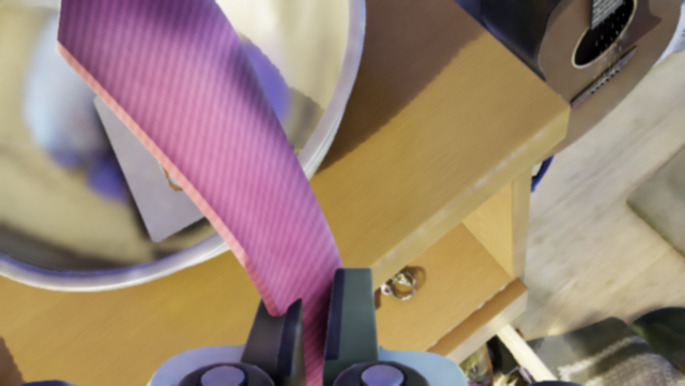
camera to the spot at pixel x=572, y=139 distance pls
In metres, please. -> approx. 1.193 metres
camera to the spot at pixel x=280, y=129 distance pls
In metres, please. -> approx. 0.117 metres
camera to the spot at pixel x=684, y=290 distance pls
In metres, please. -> approx. 1.590 metres
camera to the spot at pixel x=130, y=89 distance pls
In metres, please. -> approx. 0.097 metres
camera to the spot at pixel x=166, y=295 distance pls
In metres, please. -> approx. 0.292 metres
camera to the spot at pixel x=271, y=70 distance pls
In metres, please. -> approx. 0.315 metres
